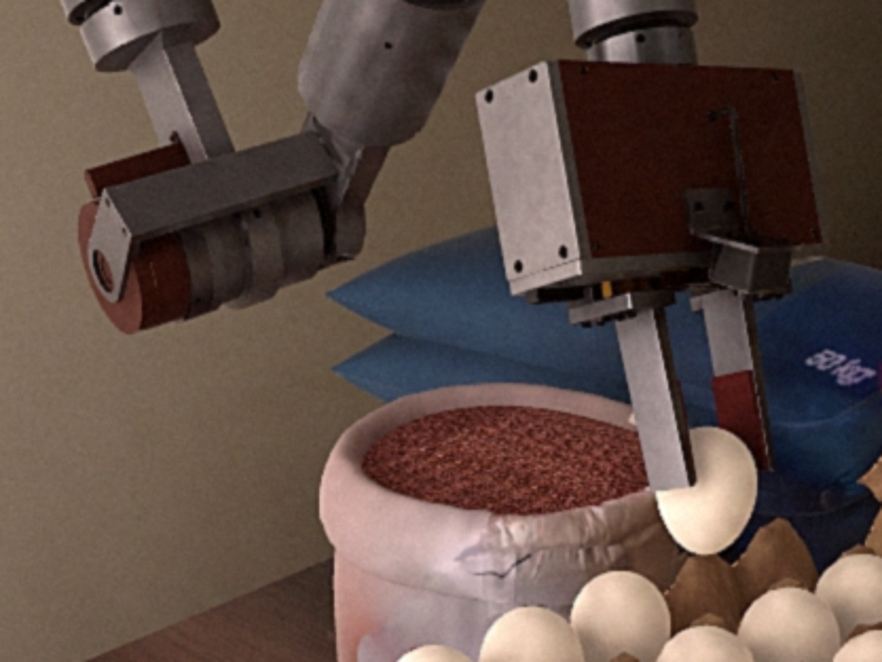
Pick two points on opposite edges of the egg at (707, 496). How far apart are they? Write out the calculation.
Actual span ≈ 5.0 cm
Endpoints: (682, 545), (738, 439)
Span in pixels = sqrt((738 - 682)^2 + (545 - 439)^2) = 120 px
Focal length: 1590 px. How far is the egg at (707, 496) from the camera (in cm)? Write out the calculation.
Depth = focal length * actual span / span in pixels = 1590 * 5.0 / 120 = 66.2 cm
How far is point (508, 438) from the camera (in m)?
1.86
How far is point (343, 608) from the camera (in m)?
1.79
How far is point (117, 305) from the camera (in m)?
0.86
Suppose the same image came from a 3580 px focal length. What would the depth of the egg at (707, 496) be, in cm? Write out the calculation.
Depth = focal length * actual span / span in pixels = 3580 * 5.0 / 120 = 149.2 cm
